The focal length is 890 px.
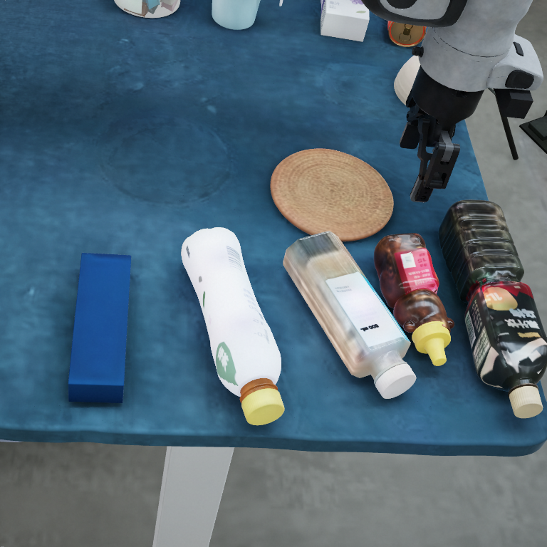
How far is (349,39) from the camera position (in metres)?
1.331

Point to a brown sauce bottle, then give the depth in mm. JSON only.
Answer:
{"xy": [404, 278], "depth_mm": 981}

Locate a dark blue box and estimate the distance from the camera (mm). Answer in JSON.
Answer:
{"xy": [90, 383], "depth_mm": 847}

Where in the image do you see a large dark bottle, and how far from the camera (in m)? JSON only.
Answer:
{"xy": [465, 232], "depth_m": 1.024}

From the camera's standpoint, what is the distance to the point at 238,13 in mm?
1276

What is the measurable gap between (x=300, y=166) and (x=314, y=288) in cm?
22.5

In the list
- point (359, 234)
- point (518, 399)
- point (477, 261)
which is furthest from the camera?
point (359, 234)

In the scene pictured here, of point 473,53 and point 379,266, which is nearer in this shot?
point 473,53

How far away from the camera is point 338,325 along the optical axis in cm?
92.9

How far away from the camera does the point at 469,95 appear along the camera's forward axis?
953 millimetres

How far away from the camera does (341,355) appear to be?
3.063ft

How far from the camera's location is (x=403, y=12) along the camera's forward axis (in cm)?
86.9

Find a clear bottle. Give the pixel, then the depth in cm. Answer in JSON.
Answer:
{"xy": [313, 265], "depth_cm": 96.6}

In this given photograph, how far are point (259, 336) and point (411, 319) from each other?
184 millimetres

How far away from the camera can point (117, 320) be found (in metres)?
0.899

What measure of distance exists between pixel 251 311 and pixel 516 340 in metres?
0.277

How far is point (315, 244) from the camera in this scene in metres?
0.984

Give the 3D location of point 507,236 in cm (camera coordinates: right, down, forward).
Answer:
(26.8, -4.2, 102.6)

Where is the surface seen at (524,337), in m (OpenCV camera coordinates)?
(0.261, 0.067, 0.930)

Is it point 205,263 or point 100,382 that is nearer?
point 100,382

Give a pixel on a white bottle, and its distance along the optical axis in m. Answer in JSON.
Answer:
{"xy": [218, 273], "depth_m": 0.926}

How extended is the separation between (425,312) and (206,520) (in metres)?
0.521

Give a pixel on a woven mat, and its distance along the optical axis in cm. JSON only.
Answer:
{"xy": [355, 195], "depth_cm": 110.7}
